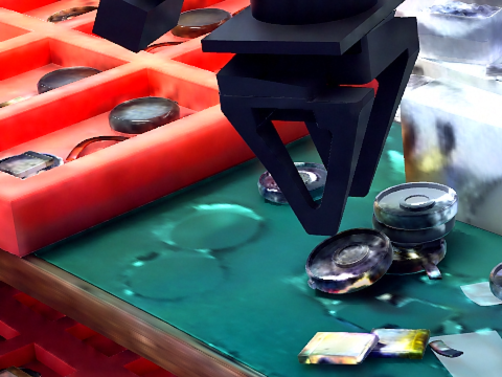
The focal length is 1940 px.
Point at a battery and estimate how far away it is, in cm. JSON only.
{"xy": [336, 348], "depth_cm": 92.4}
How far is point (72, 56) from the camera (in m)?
1.295
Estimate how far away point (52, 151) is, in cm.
116.9
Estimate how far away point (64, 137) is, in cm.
118.8
